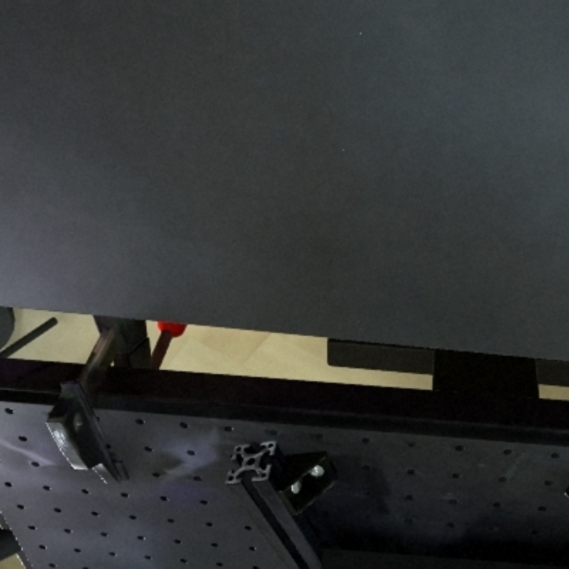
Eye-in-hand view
Test item: indicate whether pixel (231, 43) is located left or right of the gripper. I'm going with left.
Before grasping pixel (98, 251), does the gripper need to go left? Write 1 for yes and 0 for no. 1
Project the fingertip-to-pixel (98, 251) vector onto the approach axis: how long is it? Report lengths in metres. Estimated 0.30 m.
i need the depth for pixel (231, 43)
Report lengths in metres. I'd estimate 0.33 m.
